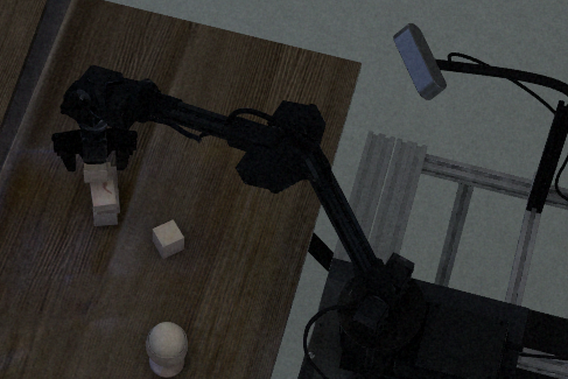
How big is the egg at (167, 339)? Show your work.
Physical size ≈ 4.2 cm
Edges: (149, 339), (185, 339)
Apparent size = 185 - 149 = 36 px
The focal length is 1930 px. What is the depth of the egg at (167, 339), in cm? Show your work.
Depth = focal length * physical size / apparent size = 1930 * 4.2 / 36 = 225.2 cm
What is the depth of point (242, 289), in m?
2.38
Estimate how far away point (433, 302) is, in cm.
230.6
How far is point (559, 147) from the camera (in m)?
2.32
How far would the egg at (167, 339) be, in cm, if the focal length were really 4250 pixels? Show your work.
Depth = focal length * physical size / apparent size = 4250 * 4.2 / 36 = 495.8 cm
